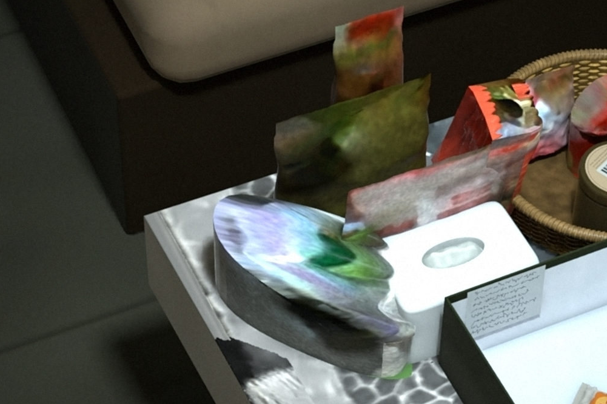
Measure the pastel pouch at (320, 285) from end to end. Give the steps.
Physical size ≈ 21.9 cm
Edges: (214, 250), (398, 311)
Size in the image = √((398 − 214)² + (311 − 250)²) = 194 px
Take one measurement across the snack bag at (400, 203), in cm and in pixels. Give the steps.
Physical size ≈ 18.7 cm
Edges: (345, 221), (498, 172)
Size in the image = √((498 − 345)² + (221 − 172)²) = 161 px
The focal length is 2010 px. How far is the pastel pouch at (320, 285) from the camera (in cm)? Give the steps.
Distance = focal length × physical size / size in the image = 2010 × 21.9 / 194 = 226.9 cm
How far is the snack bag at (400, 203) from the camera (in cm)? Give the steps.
Distance = focal length × physical size / size in the image = 2010 × 18.7 / 161 = 233.5 cm
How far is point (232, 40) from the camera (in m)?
2.663
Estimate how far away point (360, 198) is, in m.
2.161
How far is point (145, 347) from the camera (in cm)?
278.1
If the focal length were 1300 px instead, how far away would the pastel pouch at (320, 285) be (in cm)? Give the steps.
Distance = focal length × physical size / size in the image = 1300 × 21.9 / 194 = 146.8 cm
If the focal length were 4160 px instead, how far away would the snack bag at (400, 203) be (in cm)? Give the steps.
Distance = focal length × physical size / size in the image = 4160 × 18.7 / 161 = 483.2 cm
